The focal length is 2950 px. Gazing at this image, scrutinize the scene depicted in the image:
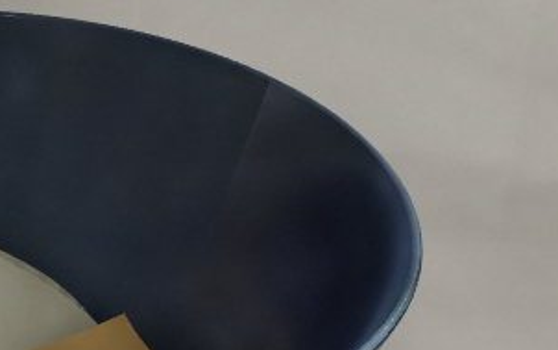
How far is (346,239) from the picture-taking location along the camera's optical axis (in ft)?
2.017

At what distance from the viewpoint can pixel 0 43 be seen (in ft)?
2.160

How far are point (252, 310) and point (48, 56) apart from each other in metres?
0.075

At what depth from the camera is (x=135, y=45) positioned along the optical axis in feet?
2.150

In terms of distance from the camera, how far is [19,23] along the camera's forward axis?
65.8 cm

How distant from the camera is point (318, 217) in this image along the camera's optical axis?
62.5 cm

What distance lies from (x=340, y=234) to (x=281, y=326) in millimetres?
25

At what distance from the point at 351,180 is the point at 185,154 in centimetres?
4.8

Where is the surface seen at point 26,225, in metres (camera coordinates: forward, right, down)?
(0.662, -0.057, 0.011)

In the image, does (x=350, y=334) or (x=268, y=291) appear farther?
(x=268, y=291)

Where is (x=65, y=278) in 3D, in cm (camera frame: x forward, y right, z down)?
(66.2, -4.8, 2.3)

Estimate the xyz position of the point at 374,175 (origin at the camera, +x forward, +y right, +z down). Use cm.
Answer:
(61.3, 2.0, 0.0)

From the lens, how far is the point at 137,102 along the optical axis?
25.81 inches

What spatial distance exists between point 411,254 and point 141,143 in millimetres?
96

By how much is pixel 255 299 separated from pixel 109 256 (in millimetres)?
41

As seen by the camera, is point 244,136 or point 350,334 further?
point 244,136

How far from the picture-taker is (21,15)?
65.8 centimetres

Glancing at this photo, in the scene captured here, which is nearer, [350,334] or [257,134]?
[350,334]

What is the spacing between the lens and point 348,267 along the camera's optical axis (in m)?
0.610

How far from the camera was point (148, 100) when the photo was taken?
2.148 ft
